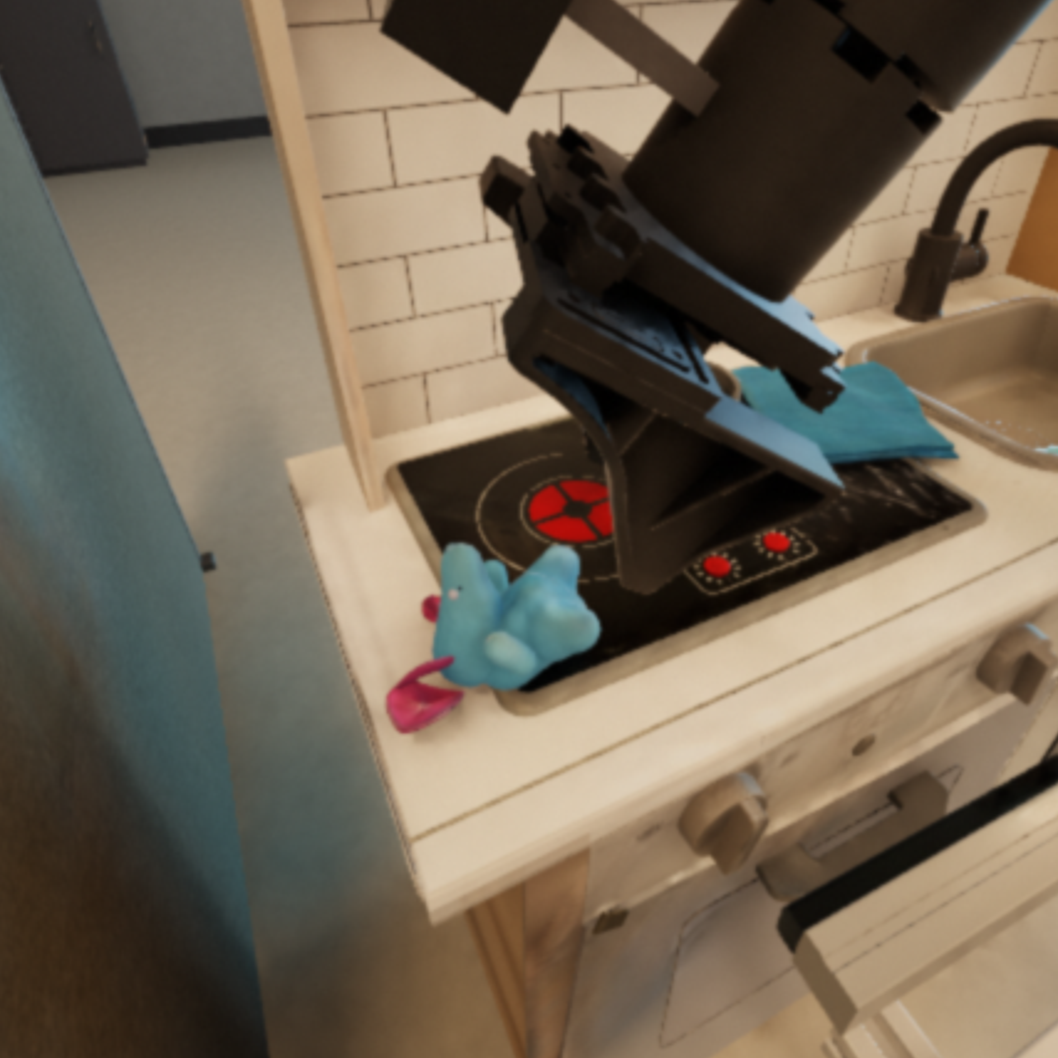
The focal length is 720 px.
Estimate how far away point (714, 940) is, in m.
0.383
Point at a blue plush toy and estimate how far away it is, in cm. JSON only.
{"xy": [476, 628], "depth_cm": 28.1}
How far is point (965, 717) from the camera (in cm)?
38.2
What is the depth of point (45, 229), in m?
0.749
